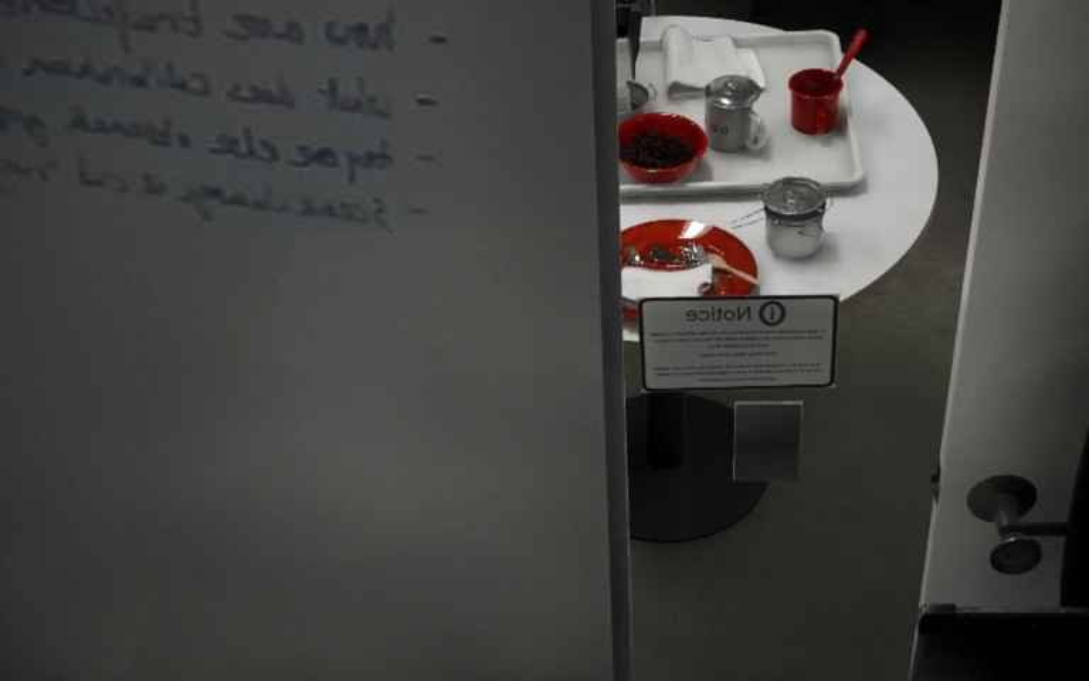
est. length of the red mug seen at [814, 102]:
12 cm
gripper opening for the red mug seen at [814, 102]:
8 cm
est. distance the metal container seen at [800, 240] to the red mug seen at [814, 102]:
32 cm
